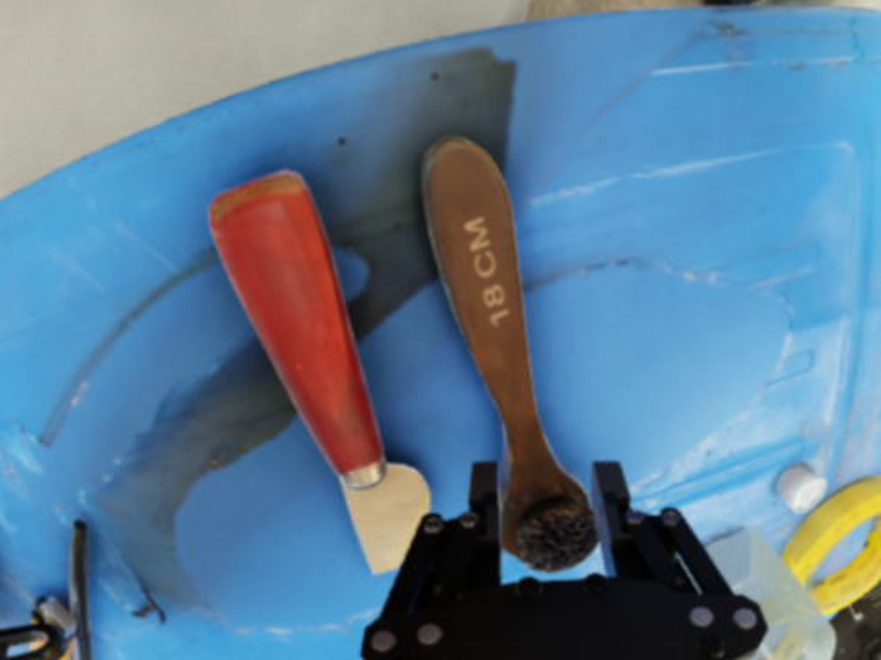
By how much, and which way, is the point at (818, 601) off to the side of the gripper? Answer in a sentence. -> The lateral move that lines the hand up with the point at (818, 601) is 18.9 cm right.
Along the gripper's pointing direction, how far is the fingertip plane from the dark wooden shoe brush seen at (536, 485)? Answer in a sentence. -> In the gripper's forward direction, the gap from the tips to the dark wooden shoe brush seen at (536, 485) measures 3.2 cm.
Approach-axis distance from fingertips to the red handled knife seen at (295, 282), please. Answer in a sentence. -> Moving straight along its axis, the tool tip reaches the level of the red handled knife seen at (295, 282) after 0.5 cm.
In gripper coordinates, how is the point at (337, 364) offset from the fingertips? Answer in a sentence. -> In the end effector's own frame, reaching the point at (337, 364) takes a move of 6.3 cm left, 3.8 cm up and 0.9 cm forward.
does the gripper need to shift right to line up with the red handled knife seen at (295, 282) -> No
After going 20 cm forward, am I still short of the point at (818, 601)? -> No
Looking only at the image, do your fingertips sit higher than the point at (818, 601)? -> Yes.
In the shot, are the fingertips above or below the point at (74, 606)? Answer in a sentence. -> In the shot, the fingertips are above the point at (74, 606).
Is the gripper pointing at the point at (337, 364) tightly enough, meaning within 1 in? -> No
